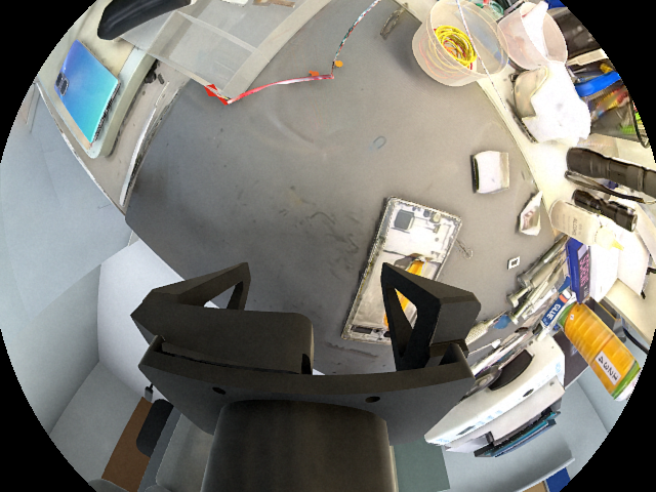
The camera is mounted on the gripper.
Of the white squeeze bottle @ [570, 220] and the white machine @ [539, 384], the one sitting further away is the white machine.
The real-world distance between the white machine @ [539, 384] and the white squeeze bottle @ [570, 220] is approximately 0.29 m.
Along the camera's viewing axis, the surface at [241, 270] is 0.14 m out.
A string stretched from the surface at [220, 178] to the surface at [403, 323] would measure 0.18 m.
